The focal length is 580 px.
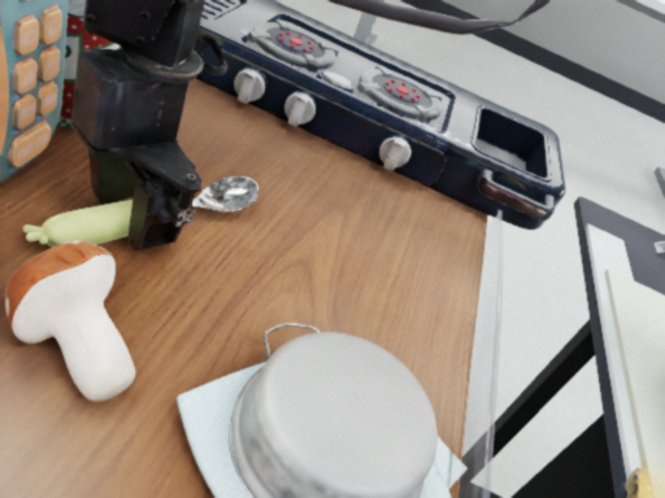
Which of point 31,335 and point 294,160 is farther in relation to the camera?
point 294,160

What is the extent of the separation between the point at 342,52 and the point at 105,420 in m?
0.442

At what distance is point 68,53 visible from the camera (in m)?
0.373

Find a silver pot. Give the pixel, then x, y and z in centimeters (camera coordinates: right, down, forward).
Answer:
(298, 438), at (-1.4, 7.8, 24.0)

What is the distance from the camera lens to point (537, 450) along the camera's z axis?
1261mm

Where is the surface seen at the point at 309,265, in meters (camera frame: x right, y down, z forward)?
(-0.015, 0.011, 0.389)

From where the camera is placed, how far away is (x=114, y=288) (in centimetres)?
31.8

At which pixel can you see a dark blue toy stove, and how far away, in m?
(311, 64), 0.521 m

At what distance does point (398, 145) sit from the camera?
1.611 feet

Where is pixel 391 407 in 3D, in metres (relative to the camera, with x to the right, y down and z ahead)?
(0.027, 0.073, 0.269)

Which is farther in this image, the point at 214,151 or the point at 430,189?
the point at 430,189

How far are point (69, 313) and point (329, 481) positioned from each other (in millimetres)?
137

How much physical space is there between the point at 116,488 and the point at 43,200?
18.8 cm

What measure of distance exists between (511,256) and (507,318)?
0.312 metres

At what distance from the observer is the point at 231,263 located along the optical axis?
364 mm

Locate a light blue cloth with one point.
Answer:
(204, 410)

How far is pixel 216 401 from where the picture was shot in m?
0.274

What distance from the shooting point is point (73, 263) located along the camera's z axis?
0.261 m

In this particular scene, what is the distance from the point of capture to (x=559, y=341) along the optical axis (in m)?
1.581
